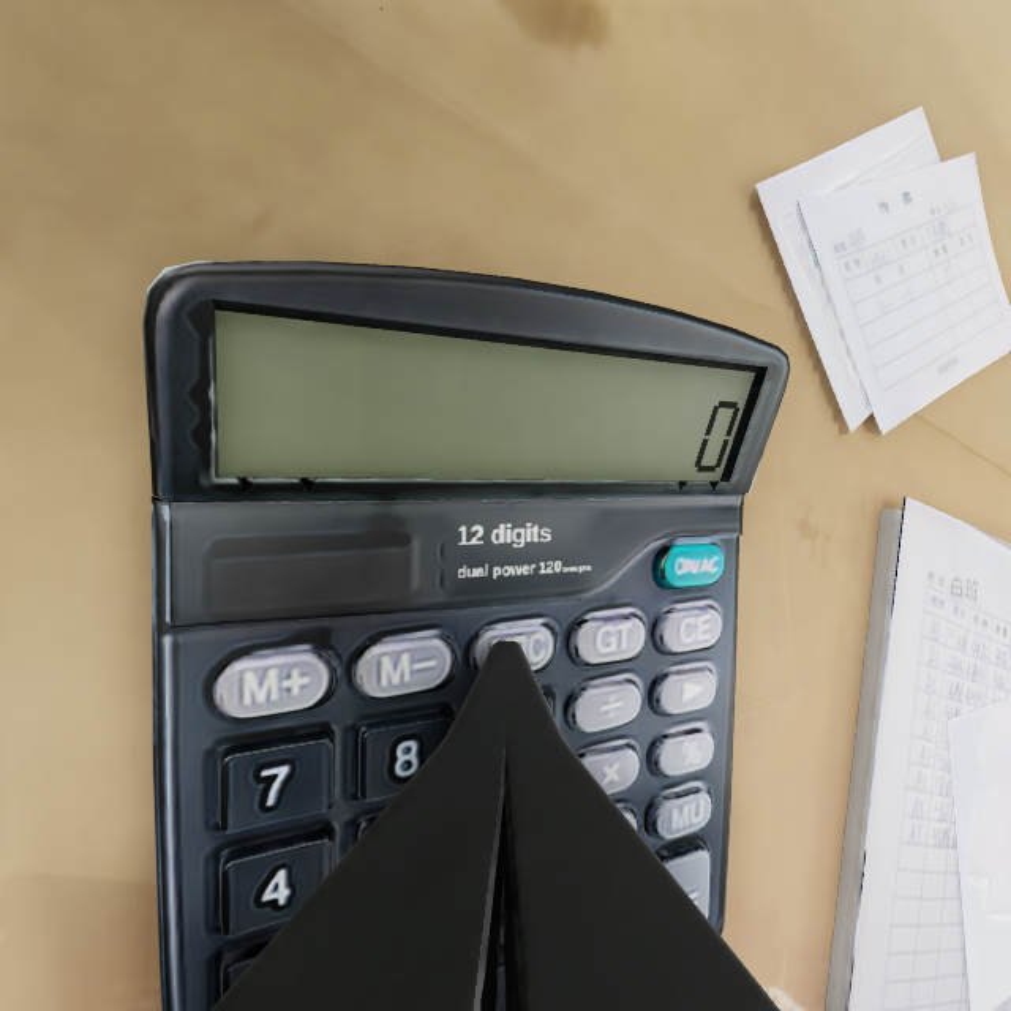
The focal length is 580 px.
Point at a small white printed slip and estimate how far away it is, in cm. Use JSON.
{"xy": [917, 247], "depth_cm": 21.0}
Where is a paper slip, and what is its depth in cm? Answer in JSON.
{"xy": [880, 147], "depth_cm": 20.6}
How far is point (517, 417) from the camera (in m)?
0.106
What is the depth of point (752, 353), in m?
0.118
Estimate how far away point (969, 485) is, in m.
0.219
